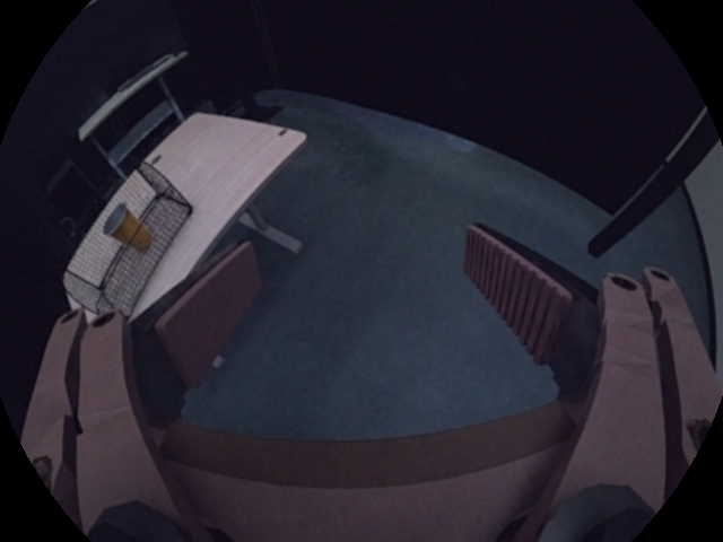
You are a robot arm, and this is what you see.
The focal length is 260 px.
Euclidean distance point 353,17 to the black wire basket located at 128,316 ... 58 in.
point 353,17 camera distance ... 33 in.
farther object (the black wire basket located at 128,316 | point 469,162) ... Point 469,162.
